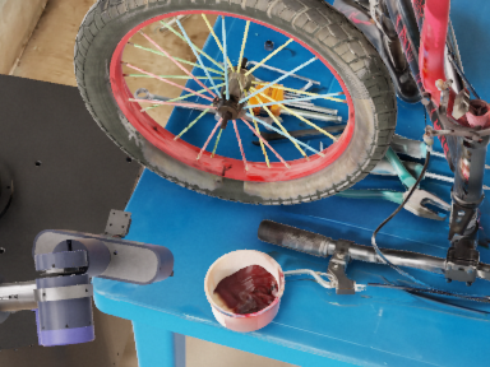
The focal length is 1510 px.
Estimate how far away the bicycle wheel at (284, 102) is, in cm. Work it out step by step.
Actual size ≈ 43.1 cm
Endpoints: (84, 102), (396, 102)
Size in the image = 396 - 84 = 312 px
Distance from the camera = focal length * actual size / size in the image = 1510 * 43.1 / 312 = 208.6 cm
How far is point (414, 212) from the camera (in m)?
2.131
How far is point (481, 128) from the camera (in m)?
1.878
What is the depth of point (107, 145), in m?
2.696
